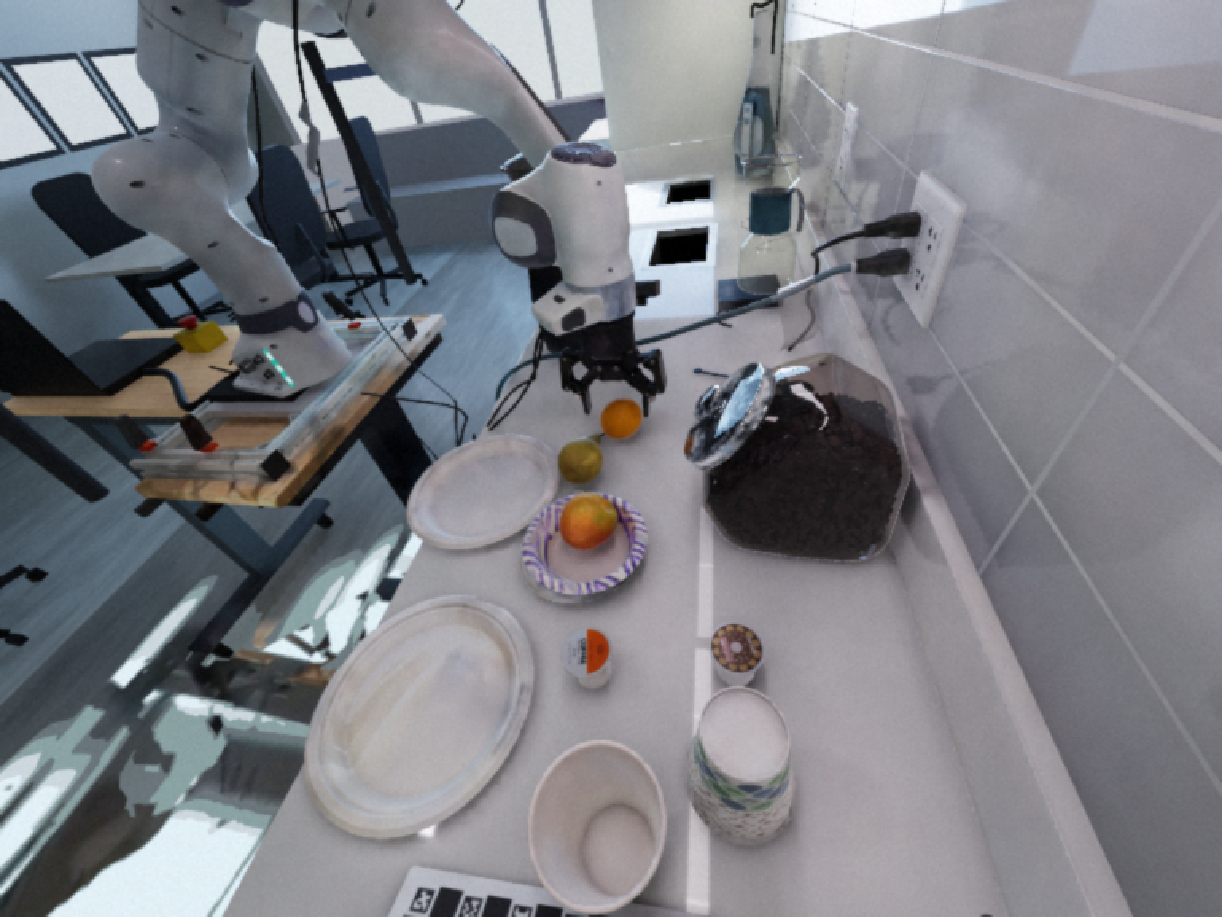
the dark jar @ (x=799, y=495)_width: 17 cm
the white plate @ (x=452, y=690) vs the paper cup @ (x=605, y=782) closest: the paper cup
